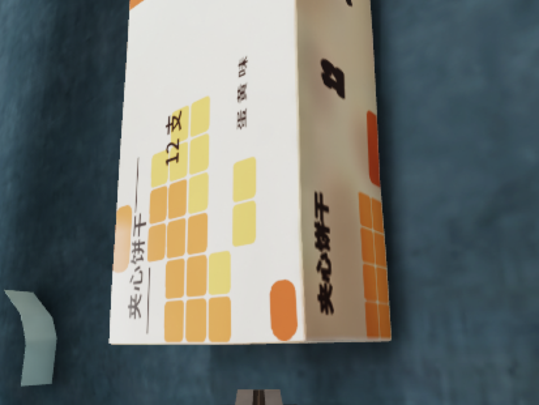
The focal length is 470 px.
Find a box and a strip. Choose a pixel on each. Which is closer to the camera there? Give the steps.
Box: at (264, 141), depth ≈ 14.1 cm
Strip: at (42, 328), depth ≈ 29.1 cm
Compare the depths: 14.1 < 29.1
Answer: box
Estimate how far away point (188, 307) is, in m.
0.151
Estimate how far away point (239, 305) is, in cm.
13.8
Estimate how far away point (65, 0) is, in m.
0.361
